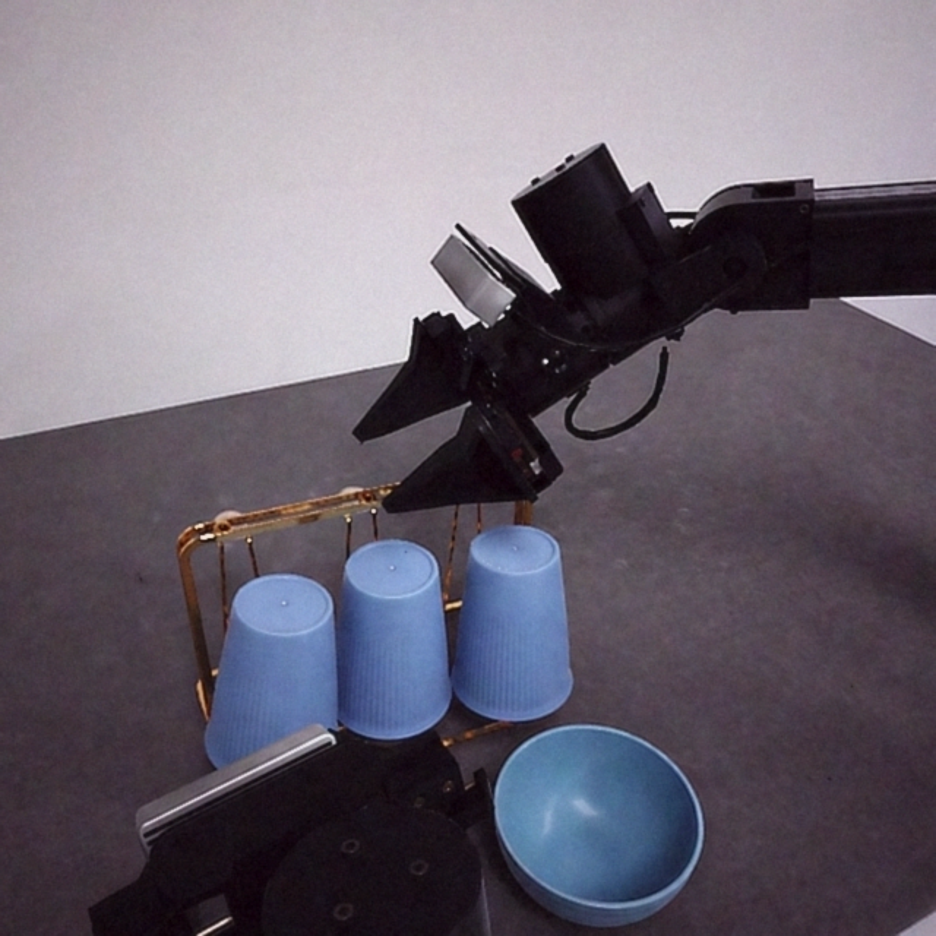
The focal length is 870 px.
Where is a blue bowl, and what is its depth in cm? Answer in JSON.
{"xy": [569, 800], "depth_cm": 55.7}
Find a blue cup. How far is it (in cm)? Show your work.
Location: (380, 658)
Endpoints: (388, 539), (396, 738)
Apparent size = √((396 - 388)² + (738 - 539)²) = 199 px
Real size ≈ 12.7 cm
Depth = focal length · real size / apparent size = 870 · 12.7 / 199 = 55.5 cm
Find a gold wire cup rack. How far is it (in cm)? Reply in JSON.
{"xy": [237, 530], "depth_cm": 51.5}
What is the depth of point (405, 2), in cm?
87.7
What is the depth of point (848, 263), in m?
0.45
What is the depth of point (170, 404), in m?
0.98
